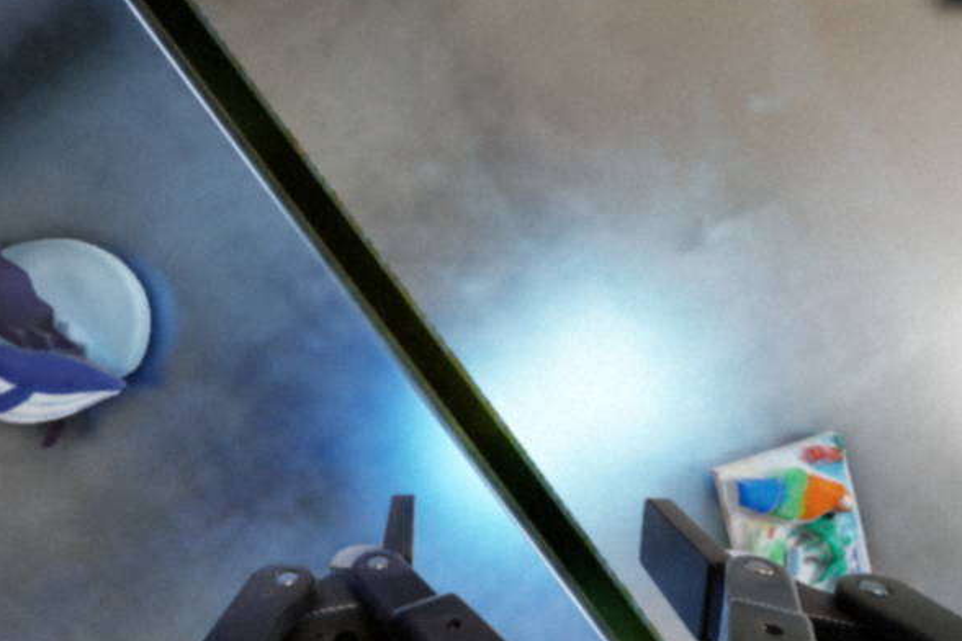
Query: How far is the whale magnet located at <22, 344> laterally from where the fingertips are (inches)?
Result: The left/right displacement of the whale magnet located at <22, 344> relative to the tool tip is 6.7 inches left.
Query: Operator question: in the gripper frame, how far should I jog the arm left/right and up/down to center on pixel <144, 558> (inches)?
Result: The in-plane displacement from the gripper axis to pixel <144, 558> amounts to 5.4 inches left and 1.2 inches down.
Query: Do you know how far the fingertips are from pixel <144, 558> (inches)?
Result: The separation between the fingertips and pixel <144, 558> measures 5.6 inches.
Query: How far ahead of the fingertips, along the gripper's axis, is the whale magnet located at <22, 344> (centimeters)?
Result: The gripper's remaining advance to be level with the whale magnet located at <22, 344> is 2.4 centimeters.
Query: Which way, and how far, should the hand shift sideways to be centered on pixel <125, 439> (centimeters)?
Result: With respect to the gripper tips, the lateral displacement of pixel <125, 439> is 14.2 centimeters left.
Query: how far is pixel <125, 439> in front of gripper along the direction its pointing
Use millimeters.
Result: In the pointing direction, the distance still to close between the jaws and pixel <125, 439> is 32 millimeters.
